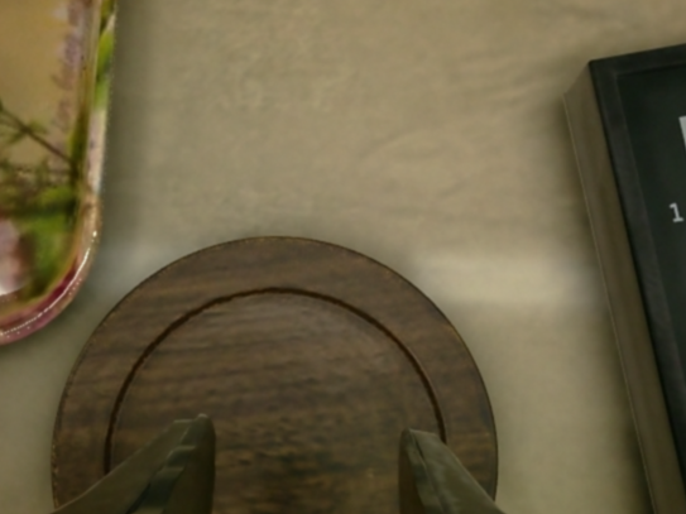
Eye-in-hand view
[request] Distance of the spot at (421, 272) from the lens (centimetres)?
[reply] 20.4 cm
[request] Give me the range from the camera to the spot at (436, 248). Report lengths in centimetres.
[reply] 20.5 cm
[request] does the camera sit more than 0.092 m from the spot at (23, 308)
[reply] yes
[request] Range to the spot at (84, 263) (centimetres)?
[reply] 18.7 cm
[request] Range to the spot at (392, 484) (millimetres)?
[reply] 192 mm
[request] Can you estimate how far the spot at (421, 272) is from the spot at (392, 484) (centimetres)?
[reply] 4.5 cm
